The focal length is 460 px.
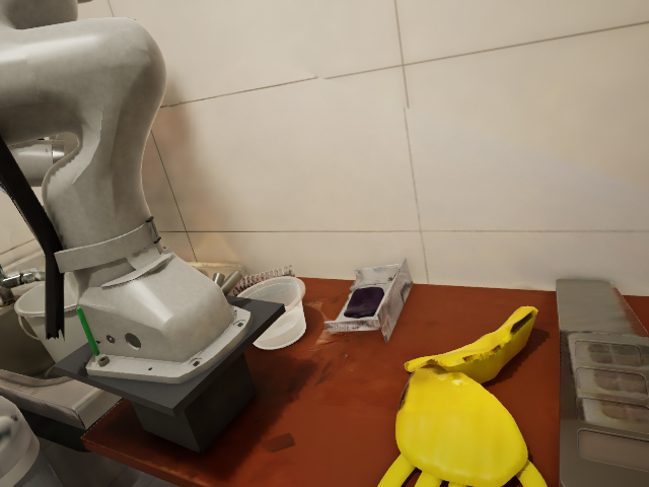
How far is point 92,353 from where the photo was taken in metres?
0.620

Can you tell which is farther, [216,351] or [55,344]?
[55,344]

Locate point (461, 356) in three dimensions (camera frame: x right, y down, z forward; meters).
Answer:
(0.174, 0.143, 0.588)

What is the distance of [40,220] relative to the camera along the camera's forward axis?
514 millimetres

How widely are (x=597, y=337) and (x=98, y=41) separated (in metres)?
0.656

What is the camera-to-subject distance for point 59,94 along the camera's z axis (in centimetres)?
47.6

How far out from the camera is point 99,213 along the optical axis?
0.525m

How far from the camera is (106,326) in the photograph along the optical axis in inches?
22.04

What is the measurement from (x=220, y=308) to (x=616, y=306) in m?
0.536

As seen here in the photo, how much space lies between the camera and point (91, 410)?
0.764 m

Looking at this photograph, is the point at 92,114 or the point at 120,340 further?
the point at 120,340

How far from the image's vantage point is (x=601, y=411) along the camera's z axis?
500 millimetres

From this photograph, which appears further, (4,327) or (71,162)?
(4,327)

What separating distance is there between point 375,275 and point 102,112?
565mm

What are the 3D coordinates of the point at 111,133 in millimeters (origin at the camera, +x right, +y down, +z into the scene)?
(-232, -120, 504)

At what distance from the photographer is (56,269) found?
1.761 ft

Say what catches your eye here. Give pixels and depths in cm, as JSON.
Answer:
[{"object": "purple sponge", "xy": [366, 303], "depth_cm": 78.9}, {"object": "white tray", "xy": [393, 281], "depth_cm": 80.1}, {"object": "folded yellow rubber glove", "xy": [518, 327], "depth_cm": 62.4}]

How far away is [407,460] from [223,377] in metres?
0.262
